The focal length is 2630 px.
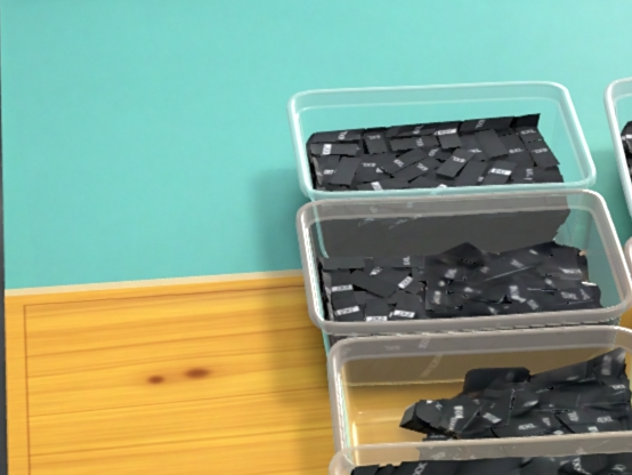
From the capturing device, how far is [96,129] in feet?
5.20

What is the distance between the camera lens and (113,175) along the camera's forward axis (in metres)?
1.54

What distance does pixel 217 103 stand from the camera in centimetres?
160.9

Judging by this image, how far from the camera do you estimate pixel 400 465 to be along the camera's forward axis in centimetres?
122.2

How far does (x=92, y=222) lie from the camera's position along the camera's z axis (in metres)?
1.50

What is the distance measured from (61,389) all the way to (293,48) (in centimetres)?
38.6

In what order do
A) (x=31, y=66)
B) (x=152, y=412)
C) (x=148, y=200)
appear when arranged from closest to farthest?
(x=152, y=412) < (x=148, y=200) < (x=31, y=66)

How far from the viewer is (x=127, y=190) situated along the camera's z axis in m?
1.53

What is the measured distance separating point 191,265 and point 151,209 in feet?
0.21

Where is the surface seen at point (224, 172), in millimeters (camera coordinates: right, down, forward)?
(-54, -38, 1540)

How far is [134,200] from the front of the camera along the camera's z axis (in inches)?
59.71

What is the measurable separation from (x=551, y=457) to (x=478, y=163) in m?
0.29

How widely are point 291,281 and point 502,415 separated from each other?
178 mm

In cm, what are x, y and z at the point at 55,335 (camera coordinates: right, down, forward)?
(-13.8, 5.2, 139.7)

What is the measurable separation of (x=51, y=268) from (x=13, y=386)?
116 millimetres

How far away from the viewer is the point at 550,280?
1395 millimetres

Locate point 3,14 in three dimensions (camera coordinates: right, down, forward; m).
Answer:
(-0.203, -0.145, 1.713)

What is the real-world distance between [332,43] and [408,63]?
0.06m

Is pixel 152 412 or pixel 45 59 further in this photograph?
pixel 45 59

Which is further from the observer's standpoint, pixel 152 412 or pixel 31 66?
pixel 31 66

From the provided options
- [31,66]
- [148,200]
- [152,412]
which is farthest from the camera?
[31,66]

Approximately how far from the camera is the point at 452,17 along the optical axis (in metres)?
1.70
